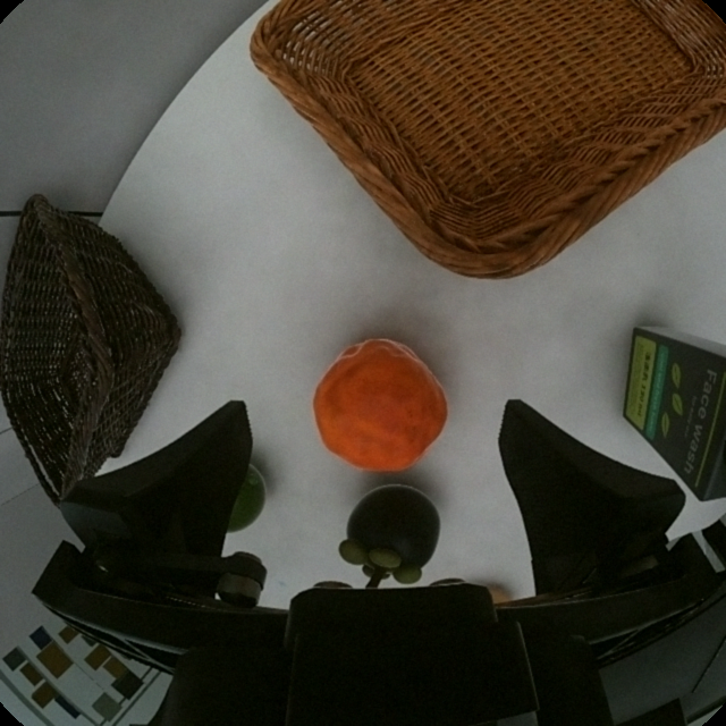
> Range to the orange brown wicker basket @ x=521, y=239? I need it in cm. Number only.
11.6
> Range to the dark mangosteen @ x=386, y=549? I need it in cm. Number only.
17.9
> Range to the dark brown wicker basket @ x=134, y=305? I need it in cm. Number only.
20.7
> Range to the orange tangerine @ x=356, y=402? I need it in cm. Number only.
16.0
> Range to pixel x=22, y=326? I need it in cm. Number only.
23.4
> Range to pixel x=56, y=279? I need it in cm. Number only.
23.4
